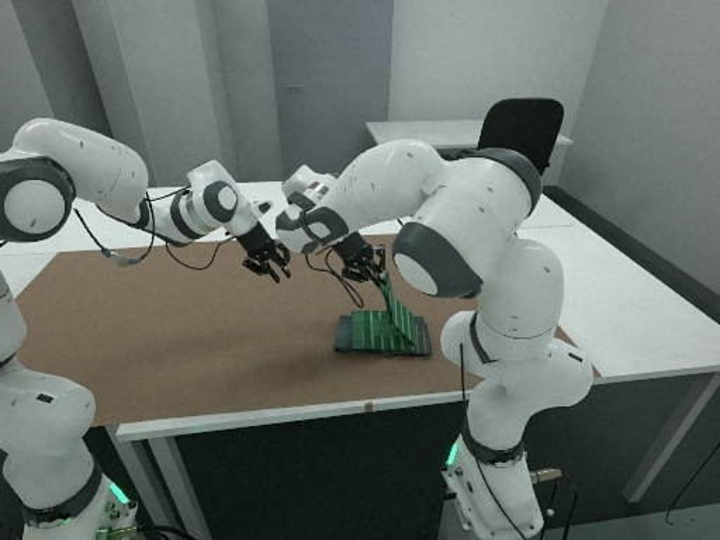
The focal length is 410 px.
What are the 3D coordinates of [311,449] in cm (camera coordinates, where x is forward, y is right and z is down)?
(166.4, -19.7, 72.8)

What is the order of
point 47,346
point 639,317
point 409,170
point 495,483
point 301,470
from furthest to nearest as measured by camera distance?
point 301,470
point 639,317
point 47,346
point 495,483
point 409,170

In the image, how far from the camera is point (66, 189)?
1.812 feet

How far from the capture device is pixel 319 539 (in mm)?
1382

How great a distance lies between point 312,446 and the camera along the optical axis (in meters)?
1.675

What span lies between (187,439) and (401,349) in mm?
1151

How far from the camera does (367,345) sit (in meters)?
1.060

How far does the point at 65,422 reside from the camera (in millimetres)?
591

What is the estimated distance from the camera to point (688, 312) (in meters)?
1.236

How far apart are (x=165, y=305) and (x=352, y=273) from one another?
1.995ft

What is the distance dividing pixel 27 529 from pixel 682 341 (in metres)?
1.543

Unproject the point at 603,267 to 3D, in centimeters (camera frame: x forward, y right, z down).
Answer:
(144.7, 86.2, -0.7)

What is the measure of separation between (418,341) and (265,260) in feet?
1.500

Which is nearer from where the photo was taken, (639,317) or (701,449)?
(639,317)

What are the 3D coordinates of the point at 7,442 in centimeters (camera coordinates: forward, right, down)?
(58.0, -49.9, 24.4)

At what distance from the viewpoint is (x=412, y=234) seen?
471mm

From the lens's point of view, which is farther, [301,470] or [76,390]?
[301,470]

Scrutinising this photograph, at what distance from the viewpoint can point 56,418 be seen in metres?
0.584

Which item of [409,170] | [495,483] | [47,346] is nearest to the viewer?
[409,170]

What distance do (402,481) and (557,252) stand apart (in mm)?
1043

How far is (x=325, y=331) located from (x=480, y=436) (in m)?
0.506

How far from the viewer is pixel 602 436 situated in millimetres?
1728
